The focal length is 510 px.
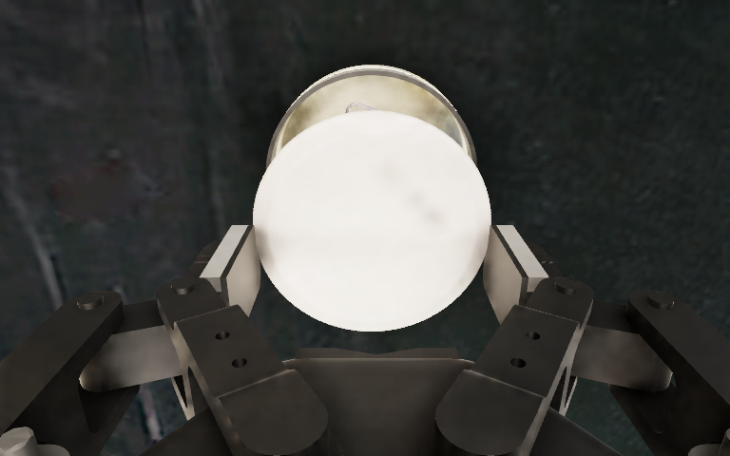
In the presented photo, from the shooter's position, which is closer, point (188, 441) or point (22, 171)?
point (188, 441)

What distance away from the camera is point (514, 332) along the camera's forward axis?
91 mm

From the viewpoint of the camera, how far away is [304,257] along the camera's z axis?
0.514ft

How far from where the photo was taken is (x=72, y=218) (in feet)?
0.668

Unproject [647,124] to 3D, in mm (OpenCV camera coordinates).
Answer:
(104, -38, 186)

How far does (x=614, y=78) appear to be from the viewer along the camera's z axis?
7.08 inches

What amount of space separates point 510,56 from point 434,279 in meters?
0.084

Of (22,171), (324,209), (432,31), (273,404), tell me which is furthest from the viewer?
(22,171)

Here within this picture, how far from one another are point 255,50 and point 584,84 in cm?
11.8

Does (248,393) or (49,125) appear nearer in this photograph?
(248,393)

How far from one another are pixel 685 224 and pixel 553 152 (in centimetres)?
6.3

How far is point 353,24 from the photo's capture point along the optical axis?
0.174 metres

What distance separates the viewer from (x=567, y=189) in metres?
0.196

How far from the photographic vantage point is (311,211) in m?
0.151

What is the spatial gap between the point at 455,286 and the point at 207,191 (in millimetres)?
103

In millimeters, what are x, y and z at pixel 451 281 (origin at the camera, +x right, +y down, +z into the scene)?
(28, 17, 160)

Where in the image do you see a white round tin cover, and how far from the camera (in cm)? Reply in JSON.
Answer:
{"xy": [369, 219], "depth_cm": 15.2}

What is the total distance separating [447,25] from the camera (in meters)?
0.174
